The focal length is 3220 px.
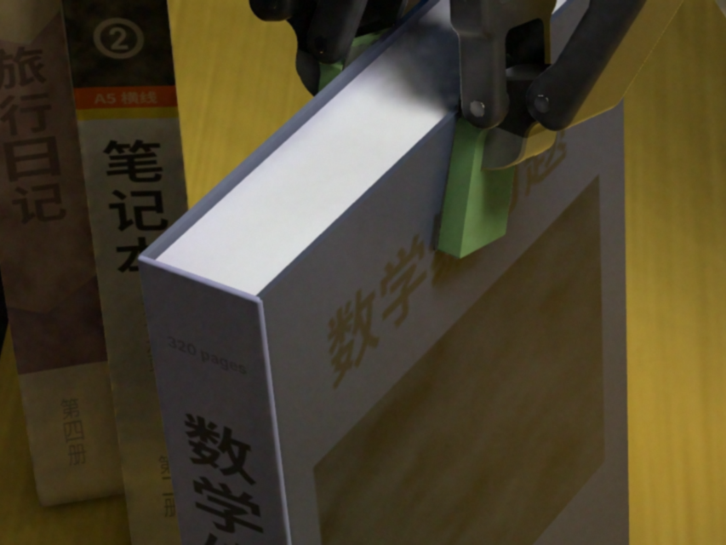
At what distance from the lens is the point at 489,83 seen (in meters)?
0.818

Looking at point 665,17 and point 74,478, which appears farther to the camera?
point 74,478

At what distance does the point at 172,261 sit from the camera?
795 millimetres

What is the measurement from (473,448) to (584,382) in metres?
0.063

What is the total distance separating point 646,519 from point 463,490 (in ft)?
0.638

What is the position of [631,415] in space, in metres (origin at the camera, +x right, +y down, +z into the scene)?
(0.095, 0.050, 1.138)

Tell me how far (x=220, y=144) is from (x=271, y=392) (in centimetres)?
48.1

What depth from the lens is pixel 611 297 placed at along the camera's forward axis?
0.956 m

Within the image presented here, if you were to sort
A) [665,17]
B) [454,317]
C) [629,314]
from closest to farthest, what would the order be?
1. [665,17]
2. [454,317]
3. [629,314]

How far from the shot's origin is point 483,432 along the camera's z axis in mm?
914

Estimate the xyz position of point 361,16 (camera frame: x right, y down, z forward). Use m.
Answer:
(0.000, -0.067, 0.841)

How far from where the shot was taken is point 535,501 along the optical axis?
37.94 inches

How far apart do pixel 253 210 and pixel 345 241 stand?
0.025 metres

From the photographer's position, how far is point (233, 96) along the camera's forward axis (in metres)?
1.296

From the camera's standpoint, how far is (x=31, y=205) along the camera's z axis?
103.5cm

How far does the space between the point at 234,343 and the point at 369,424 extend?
0.233 feet

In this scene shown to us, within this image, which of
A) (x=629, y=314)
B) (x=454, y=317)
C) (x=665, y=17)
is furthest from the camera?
(x=629, y=314)

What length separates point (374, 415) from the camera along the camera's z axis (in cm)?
85.2

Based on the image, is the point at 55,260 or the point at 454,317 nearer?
the point at 454,317

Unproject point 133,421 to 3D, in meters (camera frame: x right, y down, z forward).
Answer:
(-0.075, 0.049, 1.055)

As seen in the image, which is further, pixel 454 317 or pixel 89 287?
pixel 89 287

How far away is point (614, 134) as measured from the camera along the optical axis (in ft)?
3.004

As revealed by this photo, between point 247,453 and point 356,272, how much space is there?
2.14 inches
